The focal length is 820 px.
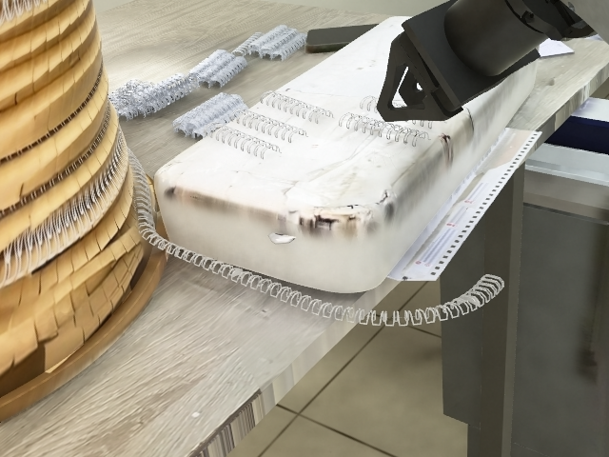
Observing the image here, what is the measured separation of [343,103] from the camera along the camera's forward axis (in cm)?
74.2

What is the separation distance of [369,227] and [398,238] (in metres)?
0.048

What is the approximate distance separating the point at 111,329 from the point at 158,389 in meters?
0.066

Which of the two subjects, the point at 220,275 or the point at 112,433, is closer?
the point at 112,433

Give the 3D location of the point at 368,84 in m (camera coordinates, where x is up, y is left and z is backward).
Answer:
(0.136, -0.061, -0.777)

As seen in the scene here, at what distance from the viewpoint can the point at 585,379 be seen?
1.304 m

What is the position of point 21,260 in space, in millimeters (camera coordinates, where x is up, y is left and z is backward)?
(-20, 182, -528)

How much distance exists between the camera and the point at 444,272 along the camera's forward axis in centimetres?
137.8

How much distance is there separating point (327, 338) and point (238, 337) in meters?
0.063

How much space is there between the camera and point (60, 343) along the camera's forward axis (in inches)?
21.65

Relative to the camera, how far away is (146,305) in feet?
2.047

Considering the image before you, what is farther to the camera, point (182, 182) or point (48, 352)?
point (182, 182)

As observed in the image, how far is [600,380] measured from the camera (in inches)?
50.67

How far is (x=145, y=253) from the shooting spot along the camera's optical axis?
25.48 inches

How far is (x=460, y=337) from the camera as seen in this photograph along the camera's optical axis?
1423 millimetres

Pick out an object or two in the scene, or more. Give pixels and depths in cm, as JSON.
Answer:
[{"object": "long spiral wire", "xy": [148, 216], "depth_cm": 67.1}]

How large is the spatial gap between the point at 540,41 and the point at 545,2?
0.028 metres
